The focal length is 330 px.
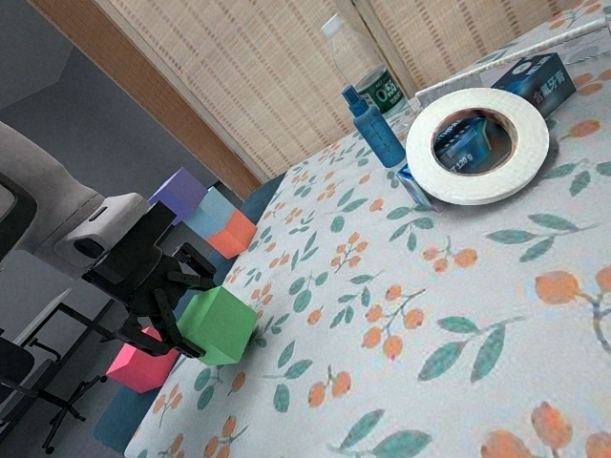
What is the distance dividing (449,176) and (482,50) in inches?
22.15

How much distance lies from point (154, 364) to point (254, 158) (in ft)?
2.16

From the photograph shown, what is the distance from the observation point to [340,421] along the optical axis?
0.28 metres

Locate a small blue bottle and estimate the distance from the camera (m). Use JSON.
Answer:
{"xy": [373, 122], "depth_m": 0.493}

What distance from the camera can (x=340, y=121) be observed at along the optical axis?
0.89 m

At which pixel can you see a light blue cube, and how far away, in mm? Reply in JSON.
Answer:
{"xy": [205, 221], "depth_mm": 679}

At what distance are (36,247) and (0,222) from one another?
0.208 feet

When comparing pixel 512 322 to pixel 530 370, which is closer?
pixel 530 370

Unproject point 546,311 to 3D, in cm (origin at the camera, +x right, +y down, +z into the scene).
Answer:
(17.2, 5.9, 23.3)

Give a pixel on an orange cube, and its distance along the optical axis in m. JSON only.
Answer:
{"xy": [230, 247], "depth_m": 0.719}

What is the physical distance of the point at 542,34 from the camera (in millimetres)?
508

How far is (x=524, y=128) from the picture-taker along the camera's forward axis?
32.7cm

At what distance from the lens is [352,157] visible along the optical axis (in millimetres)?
675

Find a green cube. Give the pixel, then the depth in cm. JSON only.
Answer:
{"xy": [215, 317], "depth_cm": 40.4}

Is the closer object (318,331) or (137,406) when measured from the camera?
(318,331)

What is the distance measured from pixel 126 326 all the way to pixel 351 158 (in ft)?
1.64

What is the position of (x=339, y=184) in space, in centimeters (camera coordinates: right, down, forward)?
(6.5, -8.5, 62.7)

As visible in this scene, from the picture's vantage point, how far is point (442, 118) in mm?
360

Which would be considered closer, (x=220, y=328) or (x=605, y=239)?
(x=605, y=239)

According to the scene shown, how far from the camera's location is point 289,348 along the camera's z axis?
0.39m

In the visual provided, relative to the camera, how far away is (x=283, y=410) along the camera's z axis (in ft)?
1.08
